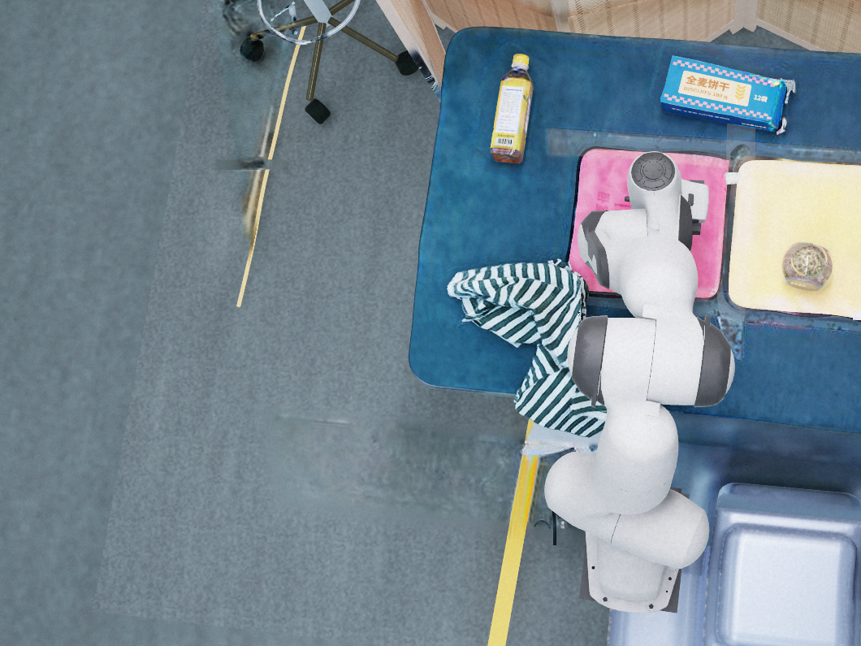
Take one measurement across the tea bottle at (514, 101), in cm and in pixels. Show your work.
Actual size ~ 19.8 cm
Endpoints: (505, 162), (520, 62)
Apparent size = sqrt((520 - 505)**2 + (162 - 62)**2) = 101 px
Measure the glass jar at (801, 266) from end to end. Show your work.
Actual size ~ 9.4 cm
Endpoints: (779, 266), (834, 266)
Apparent size = 834 - 779 = 55 px
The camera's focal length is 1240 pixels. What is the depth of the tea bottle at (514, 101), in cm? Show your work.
Depth = focal length * actual size / apparent size = 1240 * 19.8 / 101 = 243.1 cm
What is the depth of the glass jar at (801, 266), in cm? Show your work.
Depth = focal length * actual size / apparent size = 1240 * 9.4 / 55 = 211.9 cm
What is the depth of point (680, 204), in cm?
197.7
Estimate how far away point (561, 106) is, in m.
2.431
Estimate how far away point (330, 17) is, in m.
3.252
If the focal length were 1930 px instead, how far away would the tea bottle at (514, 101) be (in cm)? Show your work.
Depth = focal length * actual size / apparent size = 1930 * 19.8 / 101 = 378.4 cm
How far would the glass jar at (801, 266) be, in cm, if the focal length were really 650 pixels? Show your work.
Depth = focal length * actual size / apparent size = 650 * 9.4 / 55 = 111.1 cm
